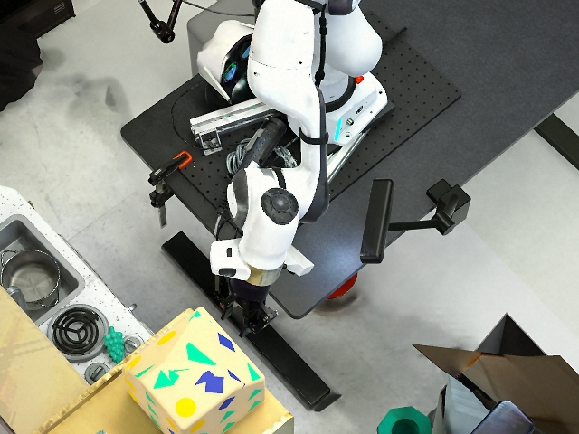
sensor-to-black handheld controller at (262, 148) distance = 3.04m
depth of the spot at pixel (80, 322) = 3.07m
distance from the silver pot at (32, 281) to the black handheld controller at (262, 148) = 0.61m
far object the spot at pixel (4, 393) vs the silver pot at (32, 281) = The silver pot at (32, 281)
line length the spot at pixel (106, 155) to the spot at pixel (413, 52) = 1.07m
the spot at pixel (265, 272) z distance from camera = 2.51m
